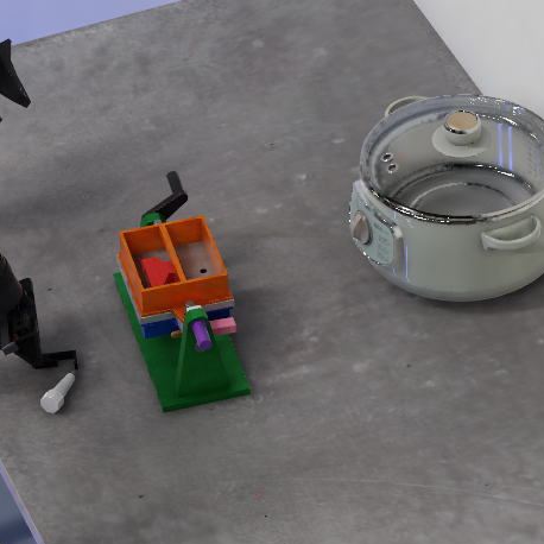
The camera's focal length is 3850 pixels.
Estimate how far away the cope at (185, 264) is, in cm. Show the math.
Actual size: about 11.0 cm
Edges: (129, 286), (218, 252)
Size in the image = sqrt((218 - 129)^2 + (286 - 252)^2) = 95 px
Depth = focal length * actual size / size in the image = 3850 * 11.0 / 95 = 445.8 cm
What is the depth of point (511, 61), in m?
4.696
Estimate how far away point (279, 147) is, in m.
4.777
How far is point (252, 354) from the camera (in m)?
4.493
